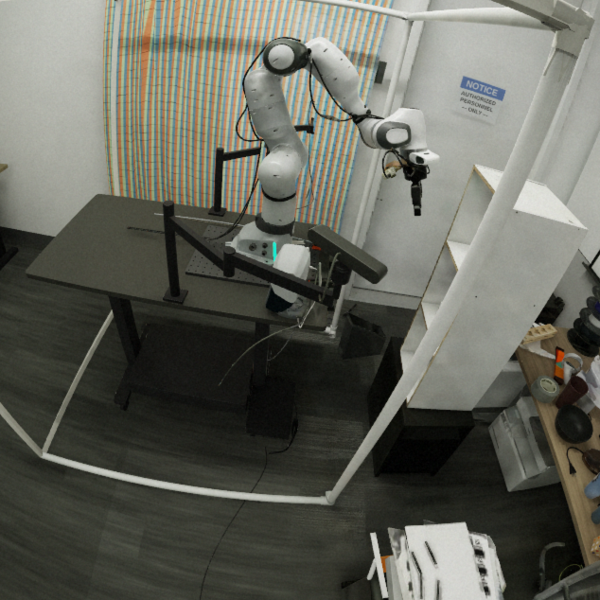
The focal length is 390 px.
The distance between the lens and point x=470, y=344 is 4 ft.
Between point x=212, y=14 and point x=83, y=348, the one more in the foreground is point x=212, y=14.
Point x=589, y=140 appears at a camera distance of 6 ft.
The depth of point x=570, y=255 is 3 ft.
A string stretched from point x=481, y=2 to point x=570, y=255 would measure 5 ft.
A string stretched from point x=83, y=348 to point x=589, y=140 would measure 11 ft.
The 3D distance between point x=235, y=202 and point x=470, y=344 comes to 5 ft.
